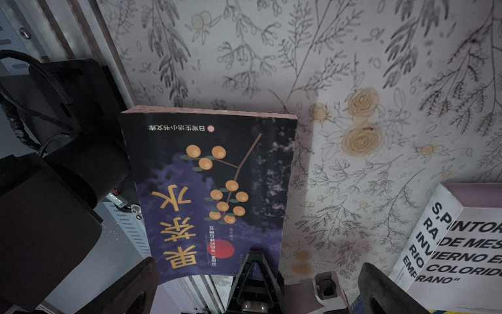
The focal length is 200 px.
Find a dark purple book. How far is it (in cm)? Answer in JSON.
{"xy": [197, 184], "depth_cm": 19.8}
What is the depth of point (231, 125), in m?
0.169
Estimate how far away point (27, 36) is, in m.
0.187
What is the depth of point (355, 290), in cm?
37.9
